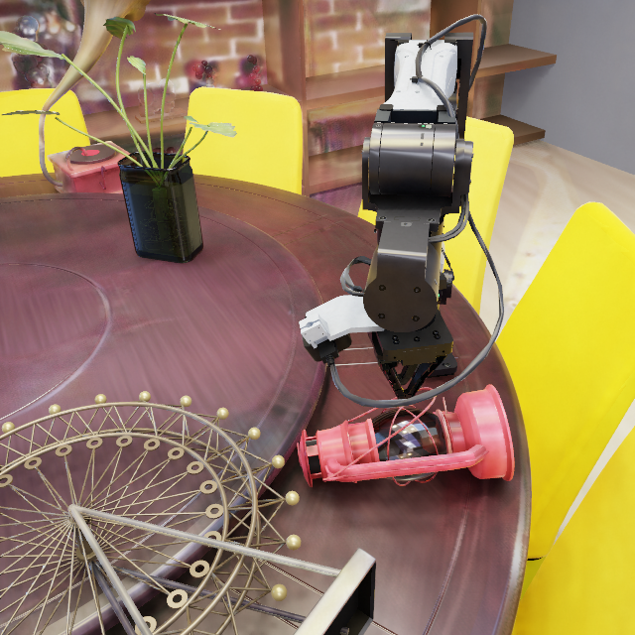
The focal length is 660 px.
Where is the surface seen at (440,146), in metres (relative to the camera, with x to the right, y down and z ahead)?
(0.094, -0.131, 0.503)

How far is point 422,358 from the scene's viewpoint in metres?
0.594

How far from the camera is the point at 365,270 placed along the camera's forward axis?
122.4cm

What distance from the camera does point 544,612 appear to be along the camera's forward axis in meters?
0.834

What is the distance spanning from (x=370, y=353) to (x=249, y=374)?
0.680 feet

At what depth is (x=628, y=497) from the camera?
694 millimetres

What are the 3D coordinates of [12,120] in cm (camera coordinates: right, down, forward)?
(-89.2, -57.6, 192.1)

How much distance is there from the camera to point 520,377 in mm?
1242

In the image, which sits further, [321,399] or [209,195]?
[209,195]

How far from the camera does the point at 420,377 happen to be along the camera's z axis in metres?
0.651

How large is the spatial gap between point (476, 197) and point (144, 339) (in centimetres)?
92.8

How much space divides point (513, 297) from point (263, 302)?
1721mm

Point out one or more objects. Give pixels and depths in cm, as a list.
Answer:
- red lantern [482, 424]: 72.9 cm
- potted plant [119, 31]: 116.7 cm

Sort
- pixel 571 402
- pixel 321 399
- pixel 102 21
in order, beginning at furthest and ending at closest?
pixel 102 21
pixel 571 402
pixel 321 399

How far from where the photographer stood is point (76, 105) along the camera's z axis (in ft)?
6.304

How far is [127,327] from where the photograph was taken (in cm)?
100.4

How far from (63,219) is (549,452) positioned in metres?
1.030

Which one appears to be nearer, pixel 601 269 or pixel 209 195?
pixel 601 269
